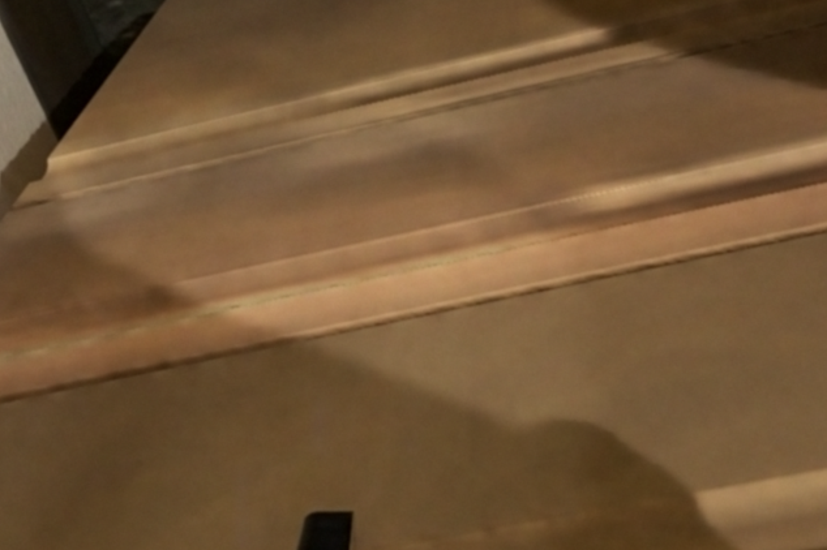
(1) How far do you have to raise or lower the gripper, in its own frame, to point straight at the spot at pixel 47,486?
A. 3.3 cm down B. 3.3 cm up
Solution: A.
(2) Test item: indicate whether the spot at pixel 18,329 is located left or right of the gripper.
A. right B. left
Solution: B.
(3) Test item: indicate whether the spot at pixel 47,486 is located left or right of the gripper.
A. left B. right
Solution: A.
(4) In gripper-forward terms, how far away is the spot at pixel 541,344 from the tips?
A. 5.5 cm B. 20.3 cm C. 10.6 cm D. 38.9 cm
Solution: C.
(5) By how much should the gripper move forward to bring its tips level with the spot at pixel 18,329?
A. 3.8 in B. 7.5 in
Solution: B.
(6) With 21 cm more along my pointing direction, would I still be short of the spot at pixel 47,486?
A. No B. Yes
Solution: A.
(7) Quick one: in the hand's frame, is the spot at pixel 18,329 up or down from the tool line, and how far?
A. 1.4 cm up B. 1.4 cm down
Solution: B.
